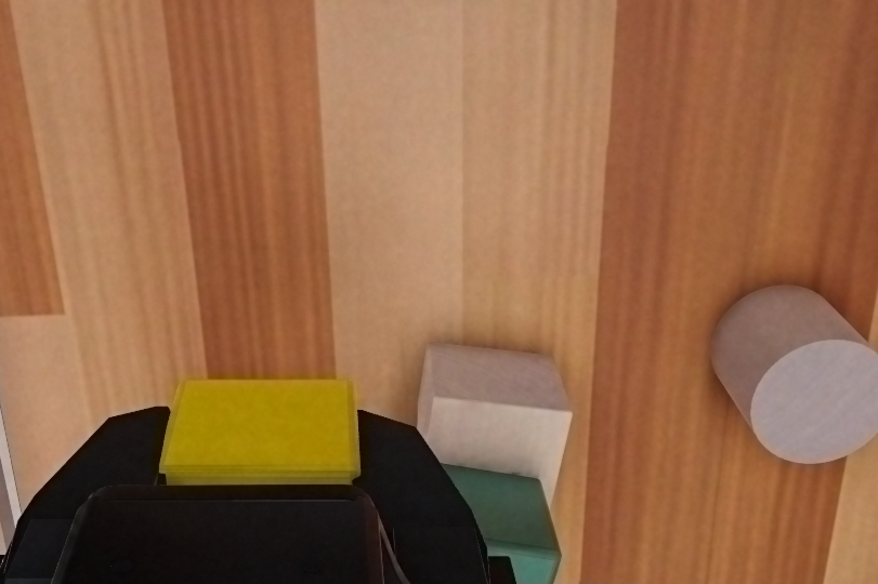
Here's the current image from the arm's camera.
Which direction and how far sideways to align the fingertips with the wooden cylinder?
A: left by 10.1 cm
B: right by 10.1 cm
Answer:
B: right by 10.1 cm
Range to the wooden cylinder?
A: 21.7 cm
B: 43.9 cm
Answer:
A: 21.7 cm
